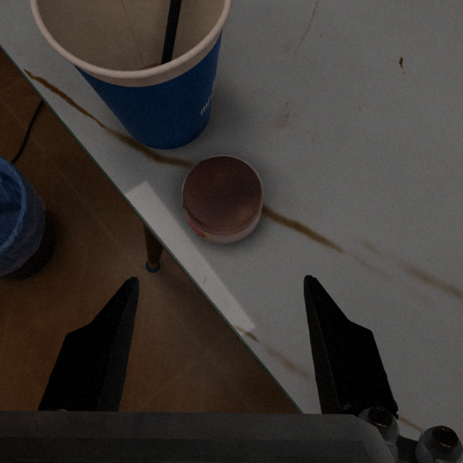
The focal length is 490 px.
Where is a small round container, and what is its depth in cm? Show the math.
Position in the image: (210, 191)
Opposite edges: (222, 155), (222, 243)
Apparent span = 243 - 155 = 88 px
True span ≈ 5.0 cm
Depth = focal length · true span / apparent span = 490 · 5.0 / 88 = 27.8 cm
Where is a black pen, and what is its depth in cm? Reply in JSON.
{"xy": [174, 20], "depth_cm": 25.8}
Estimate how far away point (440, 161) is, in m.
0.302
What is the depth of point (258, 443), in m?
0.042
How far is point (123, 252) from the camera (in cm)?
106.6
